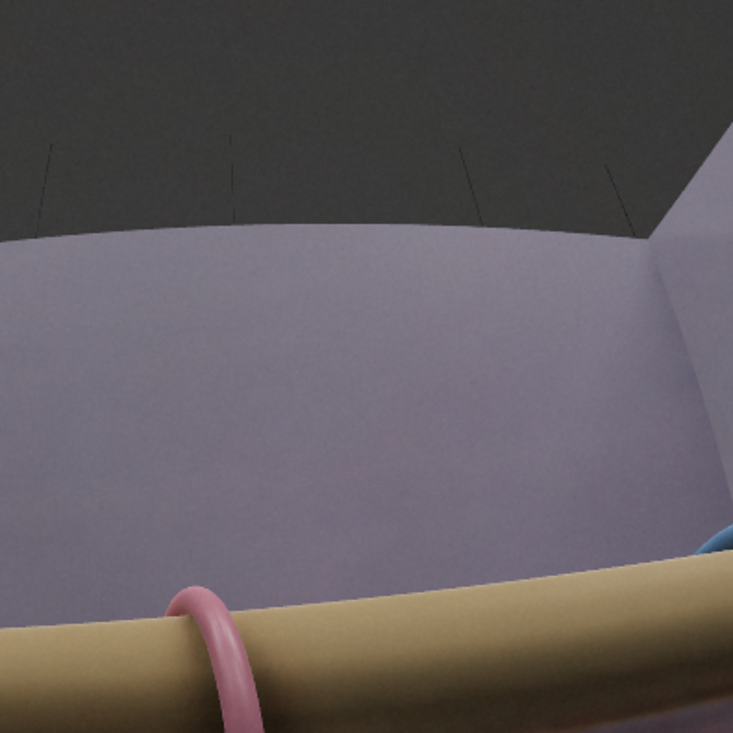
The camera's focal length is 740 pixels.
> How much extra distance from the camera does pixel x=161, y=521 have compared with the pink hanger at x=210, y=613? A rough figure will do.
Roughly 33cm.
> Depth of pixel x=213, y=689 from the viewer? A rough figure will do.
Roughly 8cm.
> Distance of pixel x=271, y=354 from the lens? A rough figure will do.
Roughly 48cm.
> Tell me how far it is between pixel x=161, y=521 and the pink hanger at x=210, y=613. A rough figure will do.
Roughly 35cm.
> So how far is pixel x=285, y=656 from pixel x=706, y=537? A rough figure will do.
Roughly 46cm.
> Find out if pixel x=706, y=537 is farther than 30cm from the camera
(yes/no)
Yes.
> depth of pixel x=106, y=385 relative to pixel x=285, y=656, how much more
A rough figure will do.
Roughly 37cm.
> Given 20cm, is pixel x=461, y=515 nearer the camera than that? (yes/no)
No.
